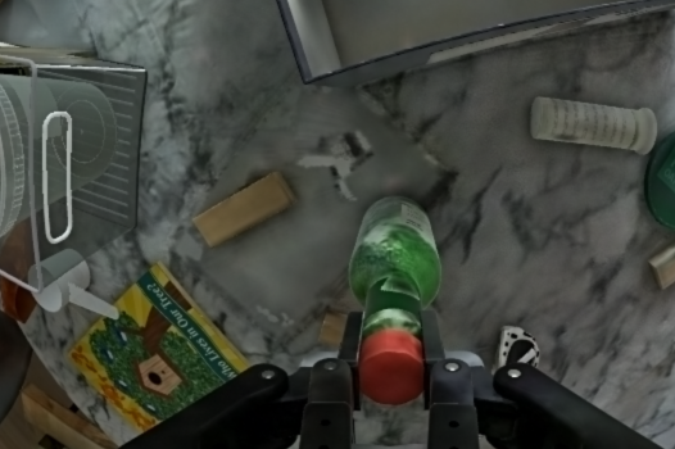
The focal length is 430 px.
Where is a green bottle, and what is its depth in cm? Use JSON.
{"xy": [398, 261], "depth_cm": 19.9}
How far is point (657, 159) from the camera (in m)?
0.294
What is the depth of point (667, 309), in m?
0.332
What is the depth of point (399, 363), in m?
0.132
